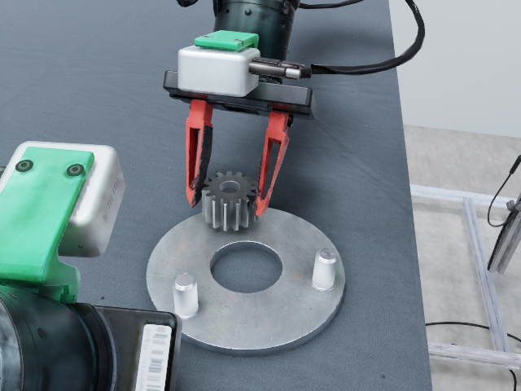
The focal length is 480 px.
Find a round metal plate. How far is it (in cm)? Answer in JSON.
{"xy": [187, 251], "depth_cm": 34.7}
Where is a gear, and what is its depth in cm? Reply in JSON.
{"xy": [216, 207], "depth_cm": 34.9}
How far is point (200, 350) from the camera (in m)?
0.29
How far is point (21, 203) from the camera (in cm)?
17.2
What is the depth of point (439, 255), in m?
1.67
